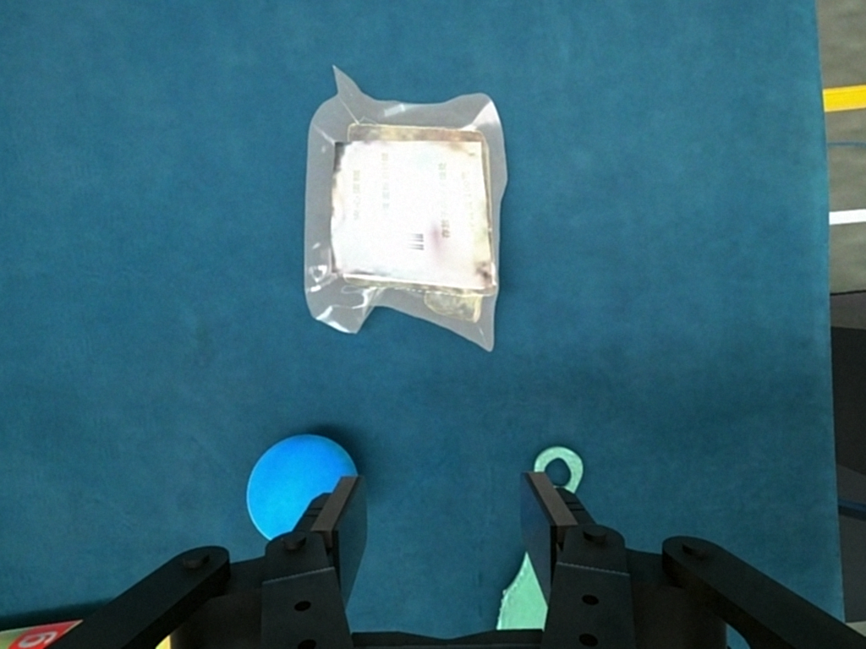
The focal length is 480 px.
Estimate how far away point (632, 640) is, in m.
0.065
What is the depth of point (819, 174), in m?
0.302
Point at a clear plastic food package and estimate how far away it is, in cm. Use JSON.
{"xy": [405, 243], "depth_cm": 26.6}
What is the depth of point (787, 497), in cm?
31.7
